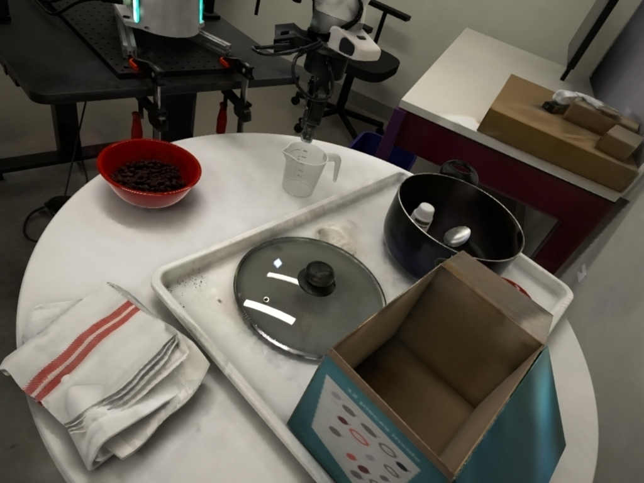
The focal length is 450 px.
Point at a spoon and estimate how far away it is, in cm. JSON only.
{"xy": [456, 236], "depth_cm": 91.7}
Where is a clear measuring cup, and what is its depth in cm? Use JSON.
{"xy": [300, 178], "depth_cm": 85.6}
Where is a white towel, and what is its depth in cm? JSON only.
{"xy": [120, 357], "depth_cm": 49.6}
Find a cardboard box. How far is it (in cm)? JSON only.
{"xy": [392, 400], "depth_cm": 60.2}
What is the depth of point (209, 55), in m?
1.03
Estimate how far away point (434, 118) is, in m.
1.46
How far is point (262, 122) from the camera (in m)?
2.65
